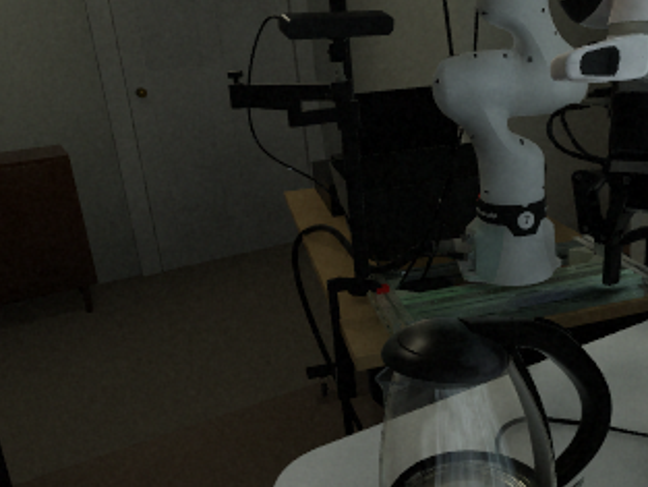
Looking through the camera, the glass kettle at (481, 419) is about 51.0 cm away.
From where the picture was taken, the spot at (613, 166) is about 57.4 cm away.
The spot at (350, 295) and the spot at (415, 251) are 17.1 cm apart.
The depth at the spot at (350, 295) is 135.9 cm.
The spot at (381, 338) has a depth from the camera of 116.1 cm.
Taking depth into account, the spot at (613, 166) and the glass kettle at (481, 419) are 24.9 cm apart.
The z-distance from the camera to the spot at (477, 112) is 108.4 cm.
Looking through the camera, the spot at (415, 251) is about 126.4 cm away.
